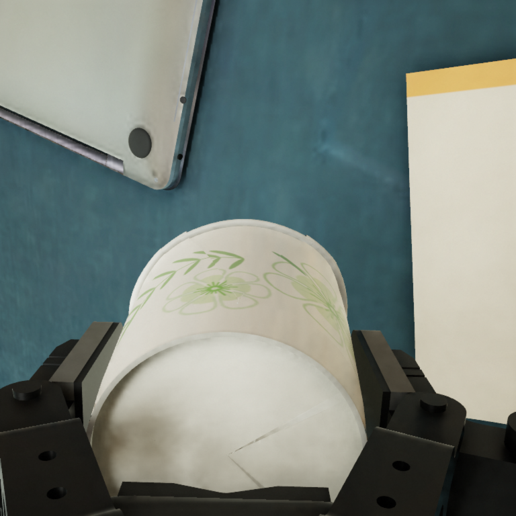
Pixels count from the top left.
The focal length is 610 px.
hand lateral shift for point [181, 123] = 33 mm left
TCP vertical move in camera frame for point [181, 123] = up
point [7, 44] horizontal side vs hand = left
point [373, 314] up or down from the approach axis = down
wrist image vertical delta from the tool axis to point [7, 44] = 98 mm up
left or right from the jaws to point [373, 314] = right
